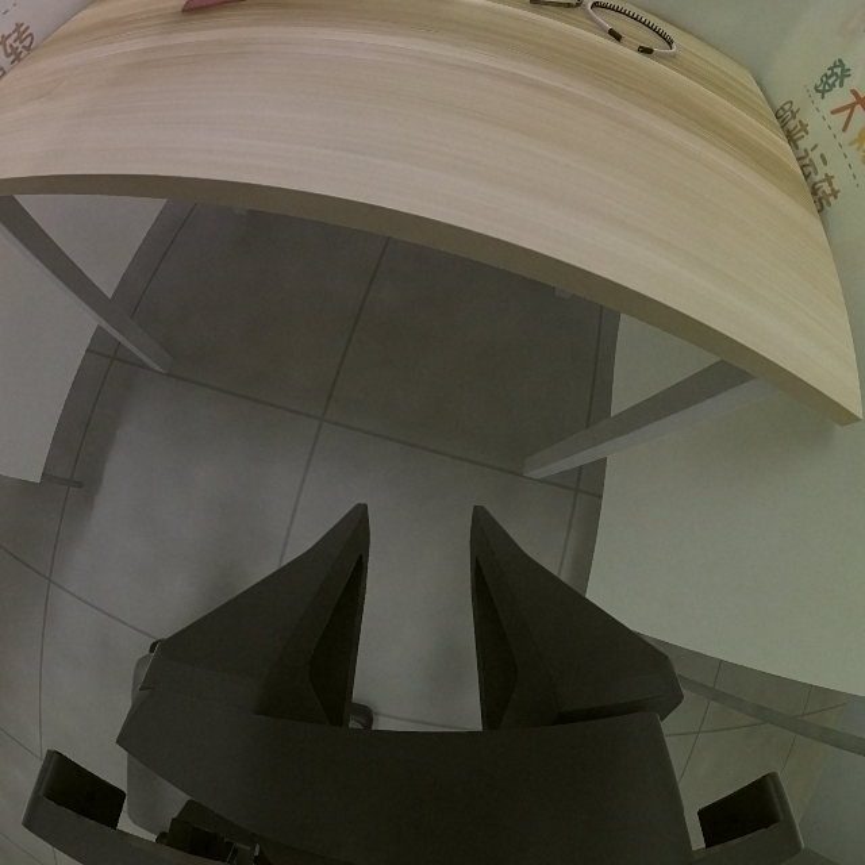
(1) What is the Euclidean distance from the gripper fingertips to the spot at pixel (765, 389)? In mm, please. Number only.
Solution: 370
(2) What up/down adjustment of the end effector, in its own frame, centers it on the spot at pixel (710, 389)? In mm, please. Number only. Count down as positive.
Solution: 66
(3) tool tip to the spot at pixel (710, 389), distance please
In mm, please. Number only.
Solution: 381
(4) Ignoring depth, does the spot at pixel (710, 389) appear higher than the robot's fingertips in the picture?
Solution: yes
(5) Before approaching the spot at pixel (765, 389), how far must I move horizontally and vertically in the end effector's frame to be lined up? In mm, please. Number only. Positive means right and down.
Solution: (311, 40)
